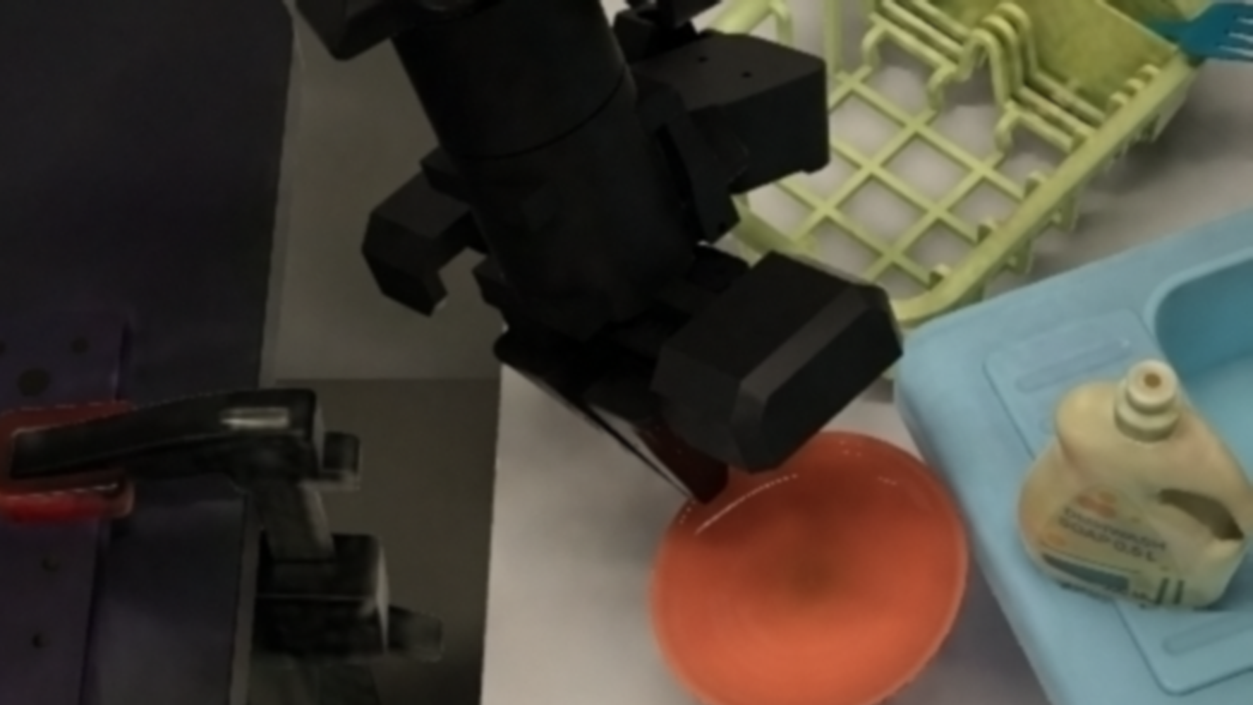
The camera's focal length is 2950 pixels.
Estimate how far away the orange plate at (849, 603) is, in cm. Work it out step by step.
Physical span ≈ 9.9 cm
Edge pixels: (656, 642), (962, 526)
Span in pixels = √((962 - 656)² + (642 - 526)²) = 327 px
Depth = focal length × physical span / span in pixels = 2950 × 9.9 / 327 = 89.3 cm
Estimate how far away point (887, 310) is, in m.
0.805
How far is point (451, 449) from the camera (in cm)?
180.1
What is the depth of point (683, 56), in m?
0.879
